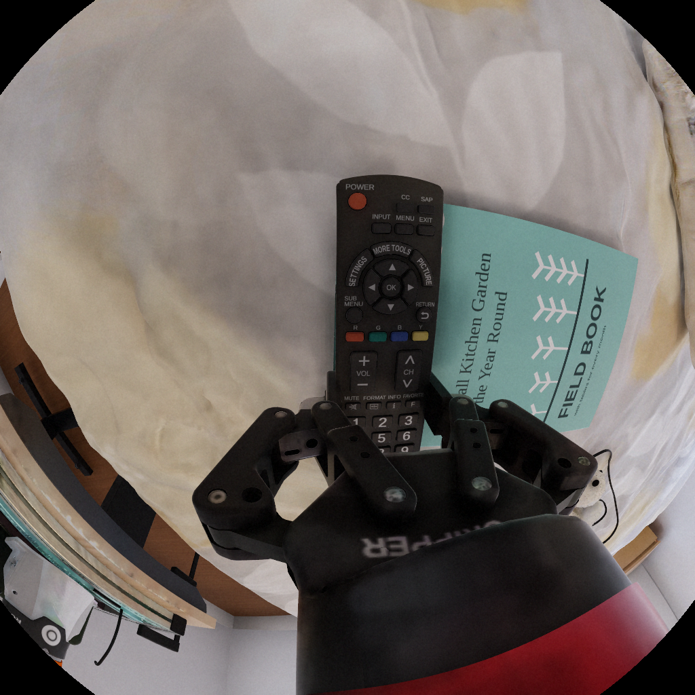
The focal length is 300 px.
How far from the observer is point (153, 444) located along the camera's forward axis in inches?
7.94

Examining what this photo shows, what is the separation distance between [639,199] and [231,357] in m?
0.416

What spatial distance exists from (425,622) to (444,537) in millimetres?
40

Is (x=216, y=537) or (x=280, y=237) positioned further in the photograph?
(x=280, y=237)

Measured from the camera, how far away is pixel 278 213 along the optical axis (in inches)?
6.69

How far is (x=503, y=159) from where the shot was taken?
0.518 ft

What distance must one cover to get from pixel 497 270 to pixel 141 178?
241 mm

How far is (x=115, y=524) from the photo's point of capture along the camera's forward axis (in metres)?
0.303

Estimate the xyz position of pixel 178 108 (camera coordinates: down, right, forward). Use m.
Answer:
(-0.155, -0.110, 0.125)

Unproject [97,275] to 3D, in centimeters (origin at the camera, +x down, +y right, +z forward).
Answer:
(-5.2, -18.1, 15.6)

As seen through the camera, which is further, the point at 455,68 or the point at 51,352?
the point at 51,352

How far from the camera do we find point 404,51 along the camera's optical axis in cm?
13.0

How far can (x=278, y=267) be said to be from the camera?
0.573 feet

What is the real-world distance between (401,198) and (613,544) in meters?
1.233

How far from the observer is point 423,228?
12.3cm

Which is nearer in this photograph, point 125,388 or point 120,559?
point 125,388

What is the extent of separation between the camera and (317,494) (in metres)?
0.253
